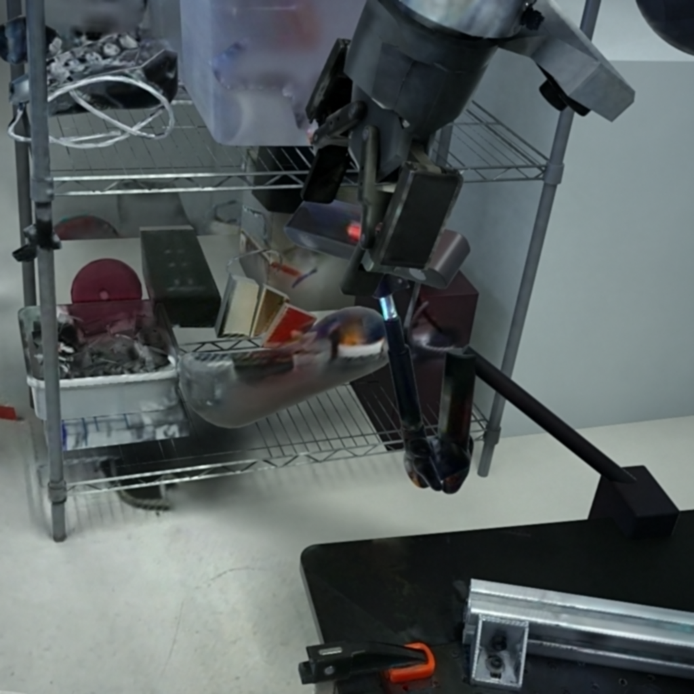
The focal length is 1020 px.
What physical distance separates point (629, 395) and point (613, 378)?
0.260ft

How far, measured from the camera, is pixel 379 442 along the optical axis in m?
2.043

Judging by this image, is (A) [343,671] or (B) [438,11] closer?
(B) [438,11]

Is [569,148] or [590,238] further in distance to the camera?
[590,238]

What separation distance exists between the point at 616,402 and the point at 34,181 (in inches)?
56.32

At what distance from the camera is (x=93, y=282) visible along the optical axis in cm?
213.2

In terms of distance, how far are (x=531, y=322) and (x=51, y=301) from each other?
1009 mm

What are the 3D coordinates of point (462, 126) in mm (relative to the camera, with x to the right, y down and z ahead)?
(263, -502, 2329)

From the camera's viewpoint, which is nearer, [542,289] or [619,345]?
[542,289]

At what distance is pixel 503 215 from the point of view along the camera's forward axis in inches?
85.72

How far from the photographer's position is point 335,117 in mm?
607

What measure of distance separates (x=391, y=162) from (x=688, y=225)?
173.4 centimetres

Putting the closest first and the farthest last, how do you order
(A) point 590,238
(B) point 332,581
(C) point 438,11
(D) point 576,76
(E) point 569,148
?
1. (C) point 438,11
2. (D) point 576,76
3. (B) point 332,581
4. (E) point 569,148
5. (A) point 590,238

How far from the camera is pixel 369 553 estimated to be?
3.099 ft

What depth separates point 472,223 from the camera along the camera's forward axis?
7.609ft

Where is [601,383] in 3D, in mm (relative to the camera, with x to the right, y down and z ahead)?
(576, 82, 2317)

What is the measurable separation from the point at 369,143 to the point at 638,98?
1513 millimetres

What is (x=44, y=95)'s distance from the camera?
4.756ft

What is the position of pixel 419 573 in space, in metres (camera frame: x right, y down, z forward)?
(0.066, 0.205, 0.930)

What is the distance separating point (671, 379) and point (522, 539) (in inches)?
59.89

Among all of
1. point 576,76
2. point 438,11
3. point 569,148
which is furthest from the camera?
point 569,148

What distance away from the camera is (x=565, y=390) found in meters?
2.293

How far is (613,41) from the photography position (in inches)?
78.26
